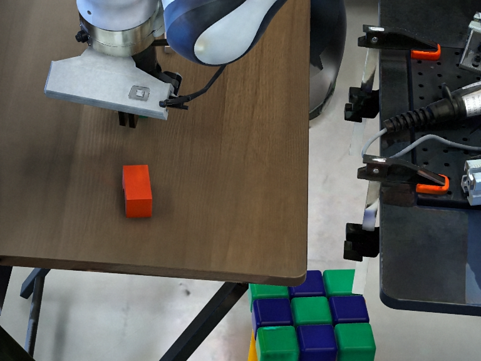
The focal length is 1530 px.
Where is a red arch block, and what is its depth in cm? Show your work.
Pixel: (137, 204)
Opposite edges: (124, 192), (150, 189)
Size in the image = sqrt((150 - 124)**2 + (192 - 189)**2) = 26 px
True size ~ 3.0 cm
Depth = focal length * true size / size in the image = 1530 * 3.0 / 26 = 176.5 cm
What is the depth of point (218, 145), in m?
1.885
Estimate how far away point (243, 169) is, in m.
1.857
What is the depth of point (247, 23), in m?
1.540
